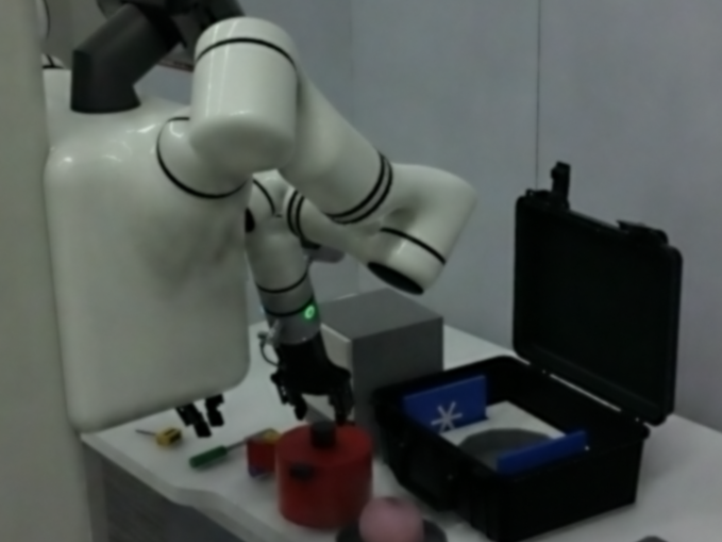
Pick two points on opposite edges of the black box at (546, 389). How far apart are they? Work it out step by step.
Actual size ≈ 39.6 cm
Edge pixels: (453, 513), (665, 232)
Size in pixels = √((665 − 453)² + (513 − 232)²) = 352 px
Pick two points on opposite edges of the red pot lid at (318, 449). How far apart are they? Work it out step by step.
Actual size ≈ 11.3 cm
Edge pixels: (280, 457), (370, 439)
Size in pixels = √((370 − 280)² + (457 − 439)²) = 92 px
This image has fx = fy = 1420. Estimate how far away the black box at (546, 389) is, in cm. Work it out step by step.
Distance = focal length × actual size / size in pixels = 1420 × 39.6 / 352 = 159.8 cm
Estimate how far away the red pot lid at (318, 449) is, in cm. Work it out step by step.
Distance = focal length × actual size / size in pixels = 1420 × 11.3 / 92 = 174.4 cm
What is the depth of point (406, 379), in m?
1.817
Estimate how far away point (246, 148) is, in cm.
106.6
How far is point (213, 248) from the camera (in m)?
1.230
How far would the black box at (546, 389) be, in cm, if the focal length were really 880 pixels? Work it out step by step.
Distance = focal length × actual size / size in pixels = 880 × 39.6 / 352 = 99.0 cm
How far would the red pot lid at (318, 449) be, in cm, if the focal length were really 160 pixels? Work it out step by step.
Distance = focal length × actual size / size in pixels = 160 × 11.3 / 92 = 19.7 cm
